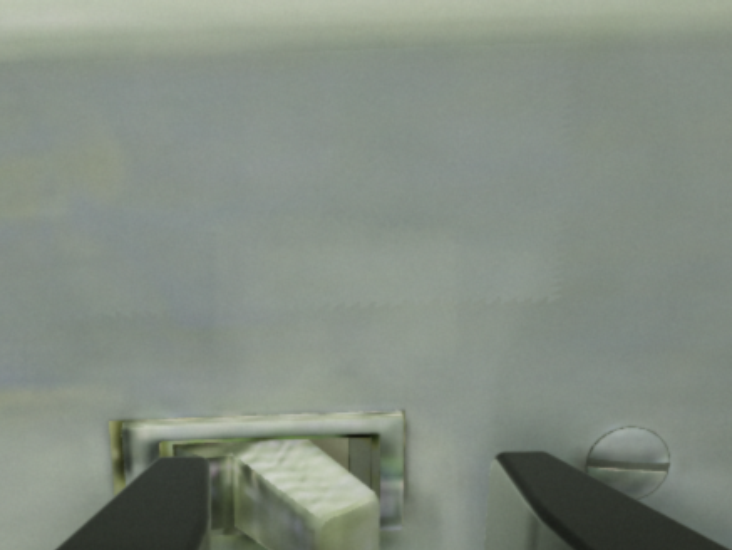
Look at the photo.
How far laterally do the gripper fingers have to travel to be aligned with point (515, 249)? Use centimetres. 1.3 to the right
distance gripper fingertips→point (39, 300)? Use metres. 0.030
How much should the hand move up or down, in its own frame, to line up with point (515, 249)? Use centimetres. 2.0 up
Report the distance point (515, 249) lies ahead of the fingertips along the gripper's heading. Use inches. 0.3
